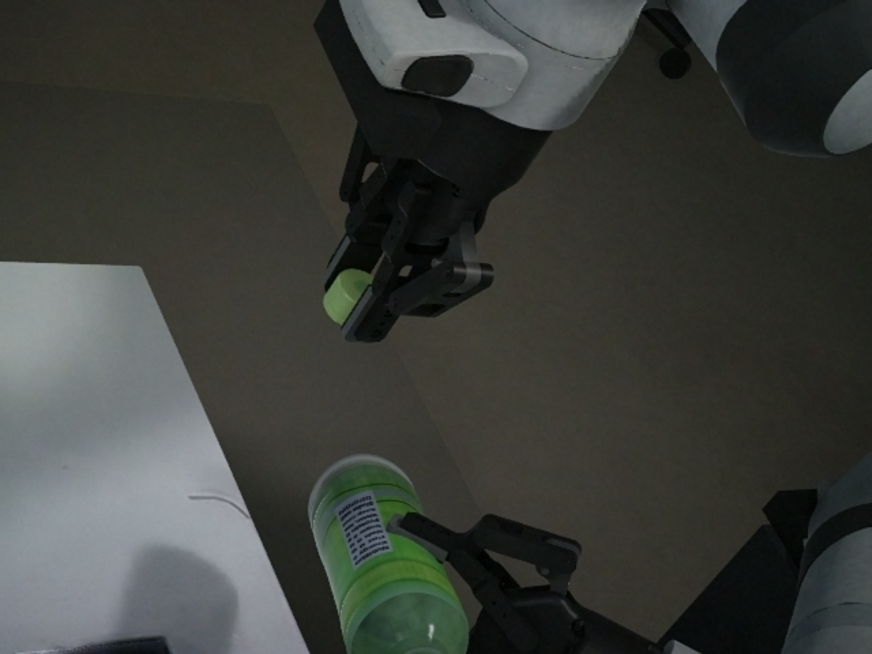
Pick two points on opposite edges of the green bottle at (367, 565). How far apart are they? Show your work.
Actual size ~ 6.0 cm
Opposite edges: (328, 577), (426, 549)
Size in the image = sqrt((426 - 328)**2 + (577 - 549)**2) = 102 px
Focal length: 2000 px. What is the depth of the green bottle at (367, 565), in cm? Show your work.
Depth = focal length * actual size / size in the image = 2000 * 6.0 / 102 = 117.6 cm
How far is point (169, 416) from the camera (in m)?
1.401
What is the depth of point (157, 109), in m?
2.954
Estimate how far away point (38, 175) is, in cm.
272.4
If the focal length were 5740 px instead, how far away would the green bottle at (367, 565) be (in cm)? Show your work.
Depth = focal length * actual size / size in the image = 5740 * 6.0 / 102 = 337.6 cm
